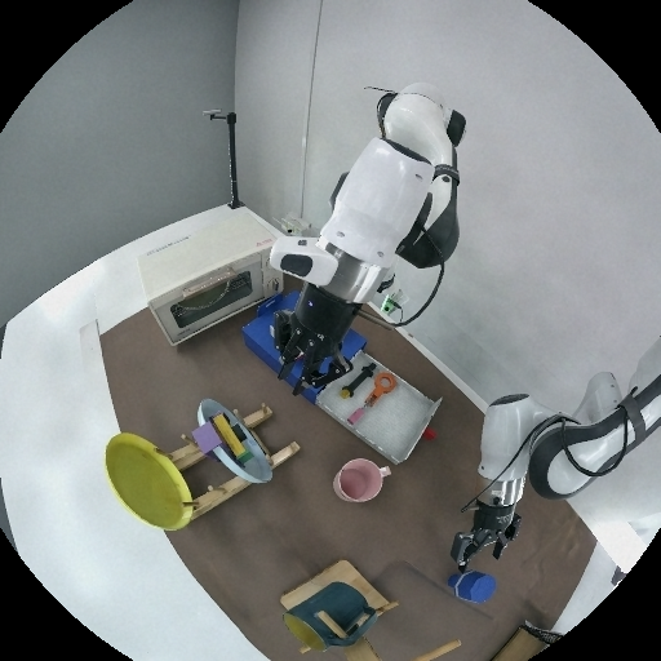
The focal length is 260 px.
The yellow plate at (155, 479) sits 33.6 centimetres from the camera.
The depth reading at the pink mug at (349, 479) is 49.8 centimetres.
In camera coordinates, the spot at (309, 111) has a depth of 121.8 centimetres.
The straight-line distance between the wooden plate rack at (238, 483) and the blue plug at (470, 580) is 48.9 centimetres.
